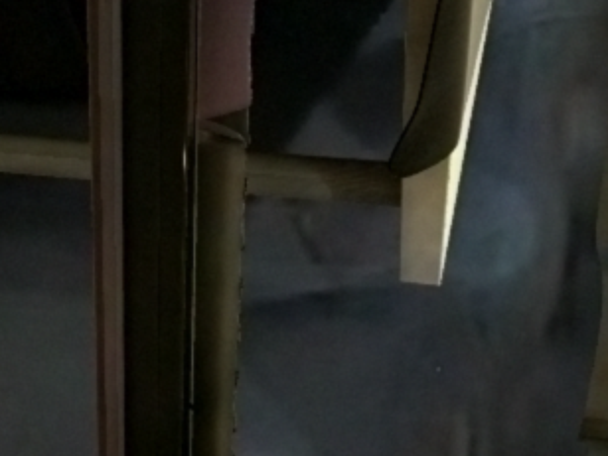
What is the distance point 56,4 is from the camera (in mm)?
760

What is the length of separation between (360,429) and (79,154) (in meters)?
0.389

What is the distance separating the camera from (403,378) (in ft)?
2.882

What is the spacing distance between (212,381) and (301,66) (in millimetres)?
1018

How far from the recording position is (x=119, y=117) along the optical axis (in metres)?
0.127

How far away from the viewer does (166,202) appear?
0.429 feet

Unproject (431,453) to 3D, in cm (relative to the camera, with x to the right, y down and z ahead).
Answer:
(11.8, 21.2, 83.2)

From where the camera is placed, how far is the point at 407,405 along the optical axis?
86.1cm

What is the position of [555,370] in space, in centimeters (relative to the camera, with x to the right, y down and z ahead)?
(23.5, 13.7, 87.0)

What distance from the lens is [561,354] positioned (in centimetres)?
87.9

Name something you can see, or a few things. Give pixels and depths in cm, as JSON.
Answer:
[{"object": "black keyboard", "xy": [156, 265], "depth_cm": 13.3}]

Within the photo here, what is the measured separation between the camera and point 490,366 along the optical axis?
87.8 centimetres

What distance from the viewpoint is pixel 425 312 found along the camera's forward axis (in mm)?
918

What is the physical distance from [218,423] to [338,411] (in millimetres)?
731
